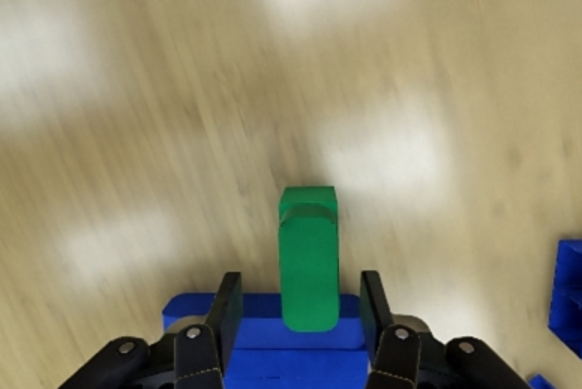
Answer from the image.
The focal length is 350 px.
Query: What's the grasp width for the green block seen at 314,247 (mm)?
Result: 28
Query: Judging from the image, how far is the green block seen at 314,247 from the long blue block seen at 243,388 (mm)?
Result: 114
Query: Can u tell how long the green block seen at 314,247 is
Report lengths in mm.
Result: 78
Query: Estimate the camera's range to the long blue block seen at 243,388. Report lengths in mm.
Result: 214
